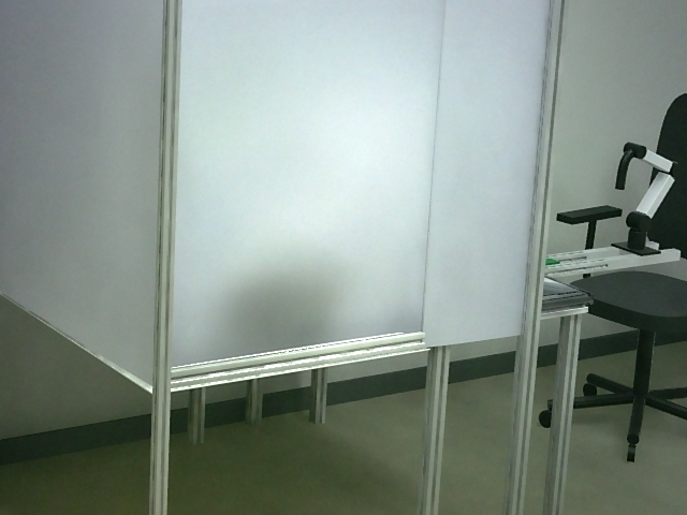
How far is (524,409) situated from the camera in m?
4.206

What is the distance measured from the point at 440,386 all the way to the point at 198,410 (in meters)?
1.288

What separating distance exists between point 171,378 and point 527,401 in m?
1.031

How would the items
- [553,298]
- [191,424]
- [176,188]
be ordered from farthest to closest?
[191,424]
[553,298]
[176,188]

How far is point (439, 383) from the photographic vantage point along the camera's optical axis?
160.97 inches

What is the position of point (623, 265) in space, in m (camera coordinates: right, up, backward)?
(0.803, -0.023, -4.716)

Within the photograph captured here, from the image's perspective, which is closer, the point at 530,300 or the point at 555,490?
the point at 530,300

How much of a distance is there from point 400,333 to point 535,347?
38.5cm

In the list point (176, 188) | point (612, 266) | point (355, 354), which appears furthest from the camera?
point (612, 266)

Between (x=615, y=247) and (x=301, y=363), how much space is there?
137.1 cm

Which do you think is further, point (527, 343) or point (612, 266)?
point (612, 266)

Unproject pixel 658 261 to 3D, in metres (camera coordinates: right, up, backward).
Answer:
(0.920, -0.011, -4.795)

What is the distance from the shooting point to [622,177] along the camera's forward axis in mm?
4696

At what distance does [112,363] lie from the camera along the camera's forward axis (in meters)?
3.800

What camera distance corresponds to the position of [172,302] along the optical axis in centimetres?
352.7

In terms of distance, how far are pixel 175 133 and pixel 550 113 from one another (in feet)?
3.402

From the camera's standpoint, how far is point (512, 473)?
13.958 feet

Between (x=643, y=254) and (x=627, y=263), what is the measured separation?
60 mm

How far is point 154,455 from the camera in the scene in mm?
3624

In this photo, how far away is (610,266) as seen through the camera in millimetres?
4687

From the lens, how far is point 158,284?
11.547 feet

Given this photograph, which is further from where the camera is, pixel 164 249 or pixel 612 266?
pixel 612 266

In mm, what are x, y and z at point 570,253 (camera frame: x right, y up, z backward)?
(656, 11, -4744)
